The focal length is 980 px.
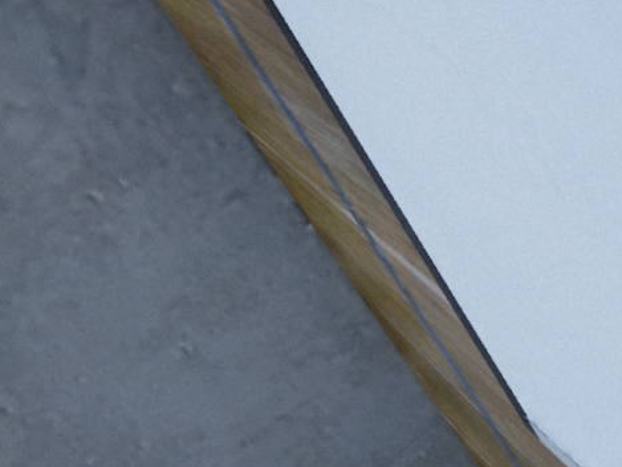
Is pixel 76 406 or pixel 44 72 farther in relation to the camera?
pixel 76 406

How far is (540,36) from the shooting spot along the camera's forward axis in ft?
0.498

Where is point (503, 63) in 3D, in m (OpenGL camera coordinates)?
(0.034, 0.030, -0.172)

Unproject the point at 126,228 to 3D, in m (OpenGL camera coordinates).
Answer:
(-0.136, 0.003, -0.729)

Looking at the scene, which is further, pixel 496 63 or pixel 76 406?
pixel 76 406

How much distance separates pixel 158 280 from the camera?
0.753m

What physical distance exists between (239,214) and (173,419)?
18.4cm

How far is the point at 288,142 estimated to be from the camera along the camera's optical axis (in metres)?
0.577

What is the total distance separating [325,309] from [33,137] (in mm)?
275

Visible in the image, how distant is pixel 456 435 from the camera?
914mm

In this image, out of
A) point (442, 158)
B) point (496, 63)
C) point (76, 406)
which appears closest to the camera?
point (496, 63)

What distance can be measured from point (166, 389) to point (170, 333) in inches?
1.98

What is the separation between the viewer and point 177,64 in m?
0.697

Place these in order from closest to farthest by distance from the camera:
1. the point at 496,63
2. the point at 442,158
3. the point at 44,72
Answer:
1. the point at 496,63
2. the point at 442,158
3. the point at 44,72

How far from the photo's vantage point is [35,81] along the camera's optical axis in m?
0.668

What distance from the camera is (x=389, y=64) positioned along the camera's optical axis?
0.776 ft

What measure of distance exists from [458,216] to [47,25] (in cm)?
45.7

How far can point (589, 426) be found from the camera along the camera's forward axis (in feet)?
1.012

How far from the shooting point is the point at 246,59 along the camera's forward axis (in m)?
0.507

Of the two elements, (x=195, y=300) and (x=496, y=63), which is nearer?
(x=496, y=63)

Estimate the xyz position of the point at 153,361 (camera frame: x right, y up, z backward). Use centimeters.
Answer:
(-12.5, -10.2, -77.7)

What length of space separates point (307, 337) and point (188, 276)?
121 mm

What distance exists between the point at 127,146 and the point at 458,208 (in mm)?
471
